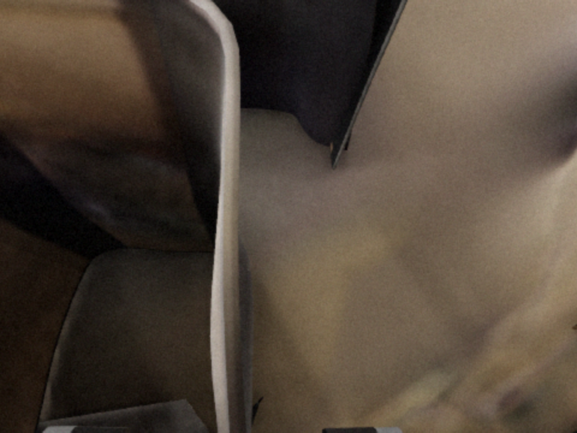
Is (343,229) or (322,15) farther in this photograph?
(343,229)

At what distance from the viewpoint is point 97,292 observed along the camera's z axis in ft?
0.94

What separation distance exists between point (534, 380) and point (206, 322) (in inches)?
8.64

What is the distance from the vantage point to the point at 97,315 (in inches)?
11.05

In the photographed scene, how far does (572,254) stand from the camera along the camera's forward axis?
31.8 centimetres

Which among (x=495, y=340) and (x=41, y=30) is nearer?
(x=41, y=30)

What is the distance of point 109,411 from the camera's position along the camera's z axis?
0.859ft

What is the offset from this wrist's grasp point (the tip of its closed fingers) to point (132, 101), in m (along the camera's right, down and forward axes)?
(-0.035, -0.083, 0.041)

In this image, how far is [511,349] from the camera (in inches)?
11.57

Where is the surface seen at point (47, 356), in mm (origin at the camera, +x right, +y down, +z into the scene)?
(-155, 90, 259)

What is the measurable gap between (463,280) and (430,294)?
0.084 ft

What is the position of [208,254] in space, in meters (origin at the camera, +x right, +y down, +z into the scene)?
(-0.058, 0.027, 0.300)

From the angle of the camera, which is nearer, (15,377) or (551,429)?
(15,377)

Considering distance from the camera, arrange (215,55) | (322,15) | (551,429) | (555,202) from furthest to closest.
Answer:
(555,202)
(551,429)
(322,15)
(215,55)

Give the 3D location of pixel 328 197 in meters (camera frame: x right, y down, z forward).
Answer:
(0.030, -0.014, 0.320)

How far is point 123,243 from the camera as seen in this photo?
0.921 ft

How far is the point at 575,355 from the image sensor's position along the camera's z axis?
0.971 feet

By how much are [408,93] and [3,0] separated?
1.032 ft

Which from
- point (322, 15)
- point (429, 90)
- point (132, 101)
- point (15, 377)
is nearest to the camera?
point (132, 101)

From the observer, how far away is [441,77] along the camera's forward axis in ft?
1.18

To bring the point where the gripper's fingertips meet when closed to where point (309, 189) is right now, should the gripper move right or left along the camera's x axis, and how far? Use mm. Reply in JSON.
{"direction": "right", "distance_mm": 28}

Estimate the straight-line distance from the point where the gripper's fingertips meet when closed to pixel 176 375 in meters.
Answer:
0.21

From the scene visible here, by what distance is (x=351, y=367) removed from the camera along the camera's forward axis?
28.3 centimetres

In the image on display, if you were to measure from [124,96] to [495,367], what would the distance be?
0.28 m

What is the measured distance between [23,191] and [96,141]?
6.1 cm

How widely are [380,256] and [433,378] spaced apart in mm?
86

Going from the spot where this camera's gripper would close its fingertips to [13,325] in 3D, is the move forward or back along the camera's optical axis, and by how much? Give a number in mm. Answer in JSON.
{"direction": "forward", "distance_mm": 135}
